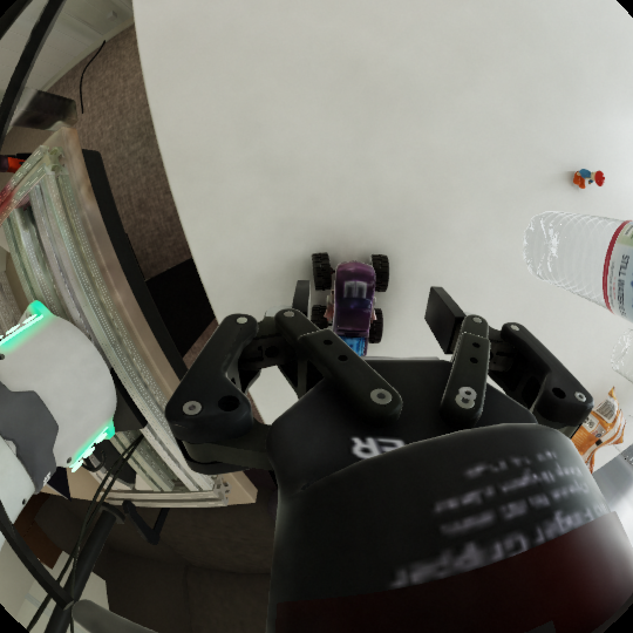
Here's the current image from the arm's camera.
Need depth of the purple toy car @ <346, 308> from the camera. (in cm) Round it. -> 18 cm.
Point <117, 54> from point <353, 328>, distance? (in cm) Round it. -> 140 cm.
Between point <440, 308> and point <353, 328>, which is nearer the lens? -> Point <440, 308>.
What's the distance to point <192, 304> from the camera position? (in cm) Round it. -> 49 cm.
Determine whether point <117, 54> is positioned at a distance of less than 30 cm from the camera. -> No.
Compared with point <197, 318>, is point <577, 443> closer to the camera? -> Yes.
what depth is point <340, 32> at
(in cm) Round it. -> 15 cm.
